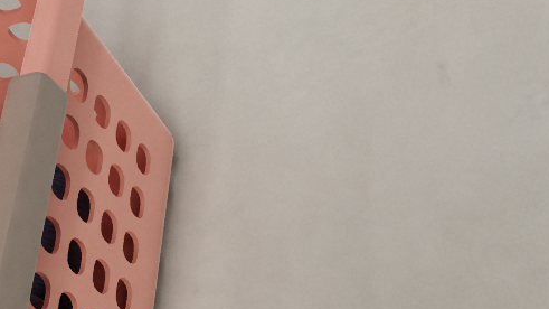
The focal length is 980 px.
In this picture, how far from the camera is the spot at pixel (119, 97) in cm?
33.2 cm

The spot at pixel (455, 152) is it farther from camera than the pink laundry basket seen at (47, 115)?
yep

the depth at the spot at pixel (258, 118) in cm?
36.1 cm

